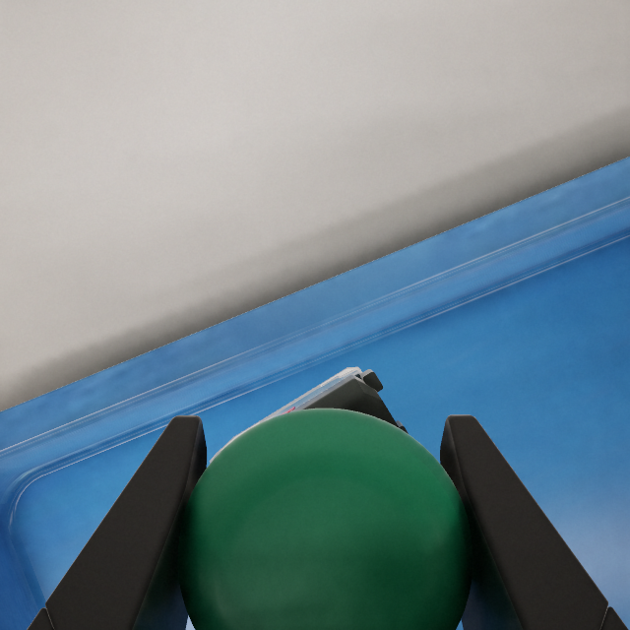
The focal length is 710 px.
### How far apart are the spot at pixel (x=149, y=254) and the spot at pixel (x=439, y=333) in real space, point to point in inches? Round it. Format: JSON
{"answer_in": 4}

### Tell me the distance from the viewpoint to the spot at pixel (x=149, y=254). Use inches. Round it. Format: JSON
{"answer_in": 10}

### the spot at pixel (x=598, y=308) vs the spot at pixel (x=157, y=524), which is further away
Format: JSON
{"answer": "spot at pixel (x=598, y=308)"}

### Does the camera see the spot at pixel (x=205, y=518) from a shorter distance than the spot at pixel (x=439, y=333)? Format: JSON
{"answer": true}

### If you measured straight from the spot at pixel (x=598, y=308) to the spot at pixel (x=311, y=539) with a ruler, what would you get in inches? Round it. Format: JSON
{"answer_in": 8}

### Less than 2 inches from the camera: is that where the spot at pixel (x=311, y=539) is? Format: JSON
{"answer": false}

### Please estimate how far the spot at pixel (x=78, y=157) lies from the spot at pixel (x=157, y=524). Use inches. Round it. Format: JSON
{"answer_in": 8}

